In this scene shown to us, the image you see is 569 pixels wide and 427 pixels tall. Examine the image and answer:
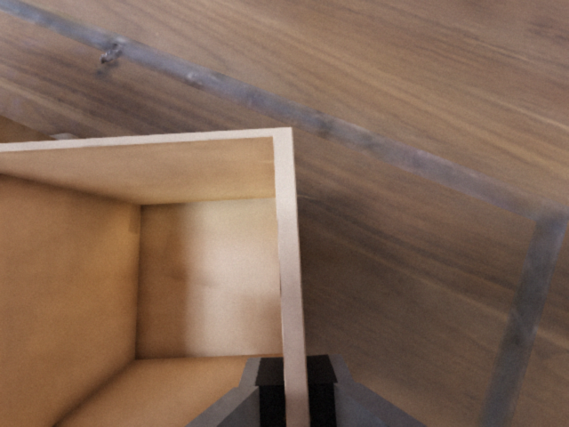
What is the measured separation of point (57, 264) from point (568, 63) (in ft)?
1.340

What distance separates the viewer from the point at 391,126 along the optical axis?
0.175 metres

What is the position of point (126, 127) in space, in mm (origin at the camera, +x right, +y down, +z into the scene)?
(-146, -79, 181)

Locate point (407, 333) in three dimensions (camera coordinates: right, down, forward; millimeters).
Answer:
(96, 94, 153)

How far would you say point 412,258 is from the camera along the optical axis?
16.0 centimetres

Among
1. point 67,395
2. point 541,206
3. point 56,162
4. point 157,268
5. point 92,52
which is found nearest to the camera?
point 56,162

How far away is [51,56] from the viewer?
192mm

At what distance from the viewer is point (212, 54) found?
0.189 meters

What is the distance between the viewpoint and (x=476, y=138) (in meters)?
0.172

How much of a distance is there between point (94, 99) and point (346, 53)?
242 mm

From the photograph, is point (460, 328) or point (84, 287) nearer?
point (84, 287)

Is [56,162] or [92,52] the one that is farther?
[92,52]

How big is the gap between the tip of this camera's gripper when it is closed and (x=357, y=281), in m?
0.100

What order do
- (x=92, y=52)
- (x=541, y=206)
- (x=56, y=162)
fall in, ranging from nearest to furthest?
(x=56, y=162), (x=541, y=206), (x=92, y=52)

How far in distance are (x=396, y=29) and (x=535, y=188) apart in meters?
0.188

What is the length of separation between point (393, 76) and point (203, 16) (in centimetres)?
19.5

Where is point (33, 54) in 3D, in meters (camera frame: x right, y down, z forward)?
(-0.247, -0.156, 0.193)

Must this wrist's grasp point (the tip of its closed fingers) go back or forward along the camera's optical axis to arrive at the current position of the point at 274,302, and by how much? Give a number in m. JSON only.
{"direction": "forward", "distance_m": 0.057}

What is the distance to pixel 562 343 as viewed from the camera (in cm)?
15.0

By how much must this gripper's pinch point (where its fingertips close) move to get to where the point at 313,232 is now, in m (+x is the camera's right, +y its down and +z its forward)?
(0.020, -0.045, 0.089)

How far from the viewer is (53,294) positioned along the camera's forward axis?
0.087 m

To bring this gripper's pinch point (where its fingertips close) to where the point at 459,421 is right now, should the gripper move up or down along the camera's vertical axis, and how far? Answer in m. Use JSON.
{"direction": "down", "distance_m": 0.092}

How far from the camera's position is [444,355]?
15.1cm

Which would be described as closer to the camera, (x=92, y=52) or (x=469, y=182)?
(x=469, y=182)

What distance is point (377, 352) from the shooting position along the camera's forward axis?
0.152 m

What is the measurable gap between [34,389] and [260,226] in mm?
120

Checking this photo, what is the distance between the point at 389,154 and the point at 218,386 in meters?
0.203
